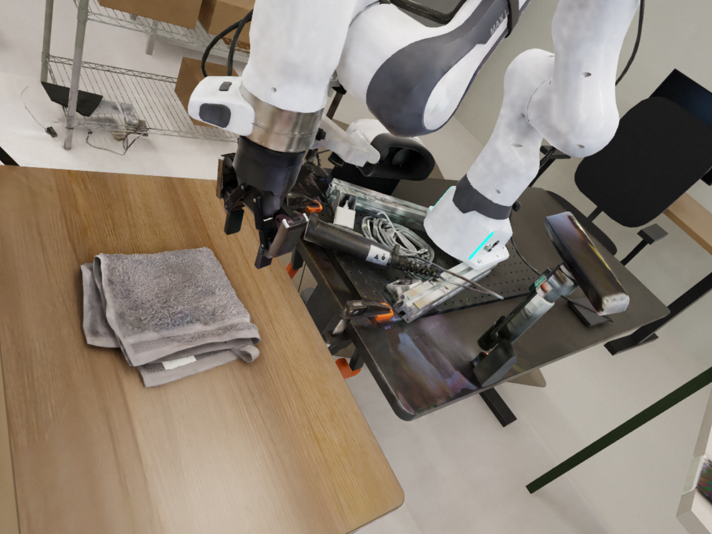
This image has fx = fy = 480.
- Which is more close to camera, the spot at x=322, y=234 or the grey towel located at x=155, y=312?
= grey towel located at x=155, y=312
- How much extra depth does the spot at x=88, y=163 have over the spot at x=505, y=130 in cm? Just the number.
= 93.5
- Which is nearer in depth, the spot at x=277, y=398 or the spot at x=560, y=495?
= spot at x=277, y=398
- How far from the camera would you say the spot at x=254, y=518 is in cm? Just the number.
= 51.0
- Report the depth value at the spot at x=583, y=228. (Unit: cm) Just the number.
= 167.4
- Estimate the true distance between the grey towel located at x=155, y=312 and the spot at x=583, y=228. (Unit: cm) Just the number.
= 151.1
